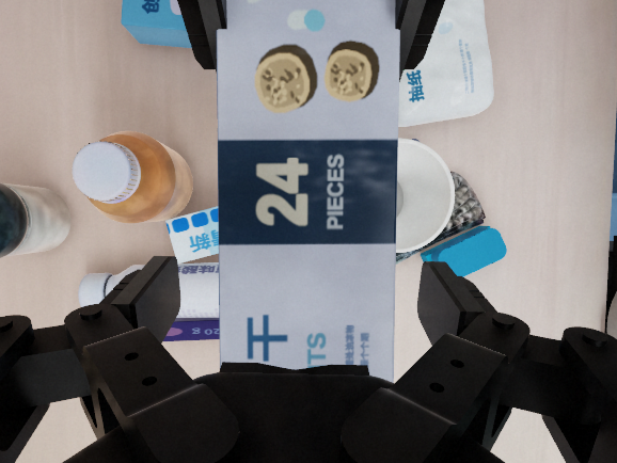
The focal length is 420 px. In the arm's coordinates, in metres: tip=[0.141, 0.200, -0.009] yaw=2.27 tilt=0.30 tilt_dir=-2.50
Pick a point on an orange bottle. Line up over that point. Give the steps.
Orange bottle: at (172, 185)
Where the gripper would land: (299, 269)
Offset right in the picture: about -0.098 m
Offset up in the picture: about 0.045 m
Picture right, in the arm's axes = (cos(yaw), sin(yaw)) = (cos(2.27), sin(2.27)) = (-0.644, 0.765)
Picture up, in the arm's axes = (-sin(yaw), cos(yaw)) = (-0.765, -0.644)
Move = offset right * picture right + offset up * picture up = -0.098 * (-0.644, 0.765) + 0.045 * (-0.765, -0.644) = (0.029, -0.104) m
Target = tip + move = (0.141, 0.200) + (0.029, -0.104) = (0.170, 0.096) m
Distance to move = sqrt(0.029^2 + (-0.104)^2) = 0.108 m
Lined up to begin with (within 0.02 m)? 0.108 >= 0.02, so no
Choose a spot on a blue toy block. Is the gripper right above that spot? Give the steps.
Blue toy block: at (491, 243)
Where the gripper would land: (299, 269)
Offset right in the picture: about 0.166 m
Offset up in the picture: about 0.002 m
Picture right, in the arm's axes = (cos(yaw), sin(yaw)) = (cos(2.27), sin(2.27)) = (-0.644, 0.765)
Picture up, in the arm's axes = (-sin(yaw), cos(yaw)) = (-0.765, -0.644)
Move = offset right * picture right + offset up * picture up = 0.166 * (-0.644, 0.765) + 0.002 * (-0.765, -0.644) = (-0.108, 0.126) m
Target = tip + move = (0.141, 0.200) + (-0.108, 0.126) = (0.033, 0.326) m
Distance to move = sqrt((-0.108)^2 + 0.126^2) = 0.166 m
Lined up (within 0.02 m)? 0.166 >= 0.02, so no
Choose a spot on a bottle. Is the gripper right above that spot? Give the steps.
Bottle: at (57, 226)
Where the gripper would land: (299, 269)
Offset right in the picture: about -0.213 m
Offset up in the picture: about 0.009 m
Picture right, in the arm's axes = (cos(yaw), sin(yaw)) = (cos(2.27), sin(2.27)) = (-0.644, 0.765)
Picture up, in the arm's axes = (-sin(yaw), cos(yaw)) = (-0.765, -0.644)
Move = offset right * picture right + offset up * picture up = -0.213 * (-0.644, 0.765) + 0.009 * (-0.765, -0.644) = (0.130, -0.169) m
Target = tip + move = (0.141, 0.200) + (0.130, -0.169) = (0.271, 0.031) m
Distance to move = sqrt(0.130^2 + (-0.169)^2) = 0.213 m
Lined up (within 0.02 m)? 0.213 >= 0.02, so no
